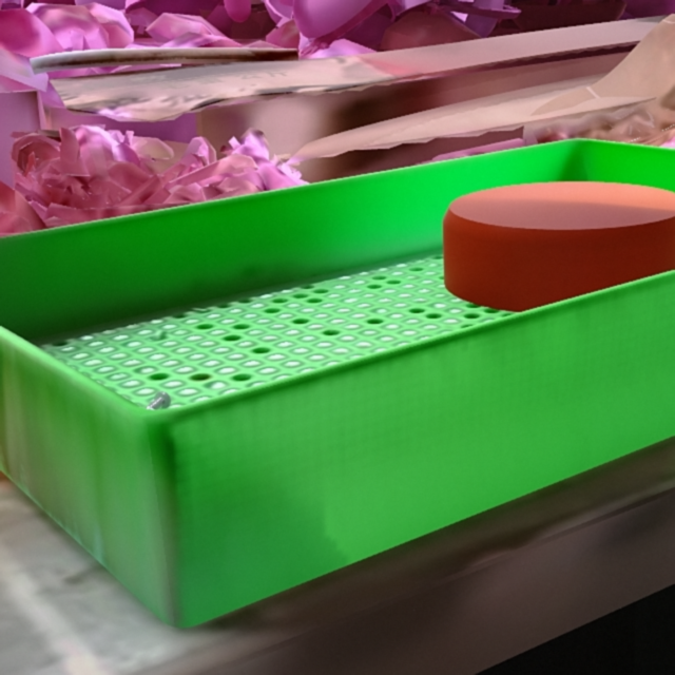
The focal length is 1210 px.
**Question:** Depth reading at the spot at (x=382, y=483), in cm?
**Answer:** 20.8

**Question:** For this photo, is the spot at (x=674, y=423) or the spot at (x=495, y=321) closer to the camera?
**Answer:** spot at (x=495, y=321)

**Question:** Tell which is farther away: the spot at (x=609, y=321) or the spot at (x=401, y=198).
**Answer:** spot at (x=401, y=198)

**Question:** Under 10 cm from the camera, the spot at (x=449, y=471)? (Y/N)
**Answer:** N

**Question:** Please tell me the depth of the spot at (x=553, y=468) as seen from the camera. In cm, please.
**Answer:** 23.5

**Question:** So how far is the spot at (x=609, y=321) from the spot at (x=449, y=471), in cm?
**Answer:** 4.4

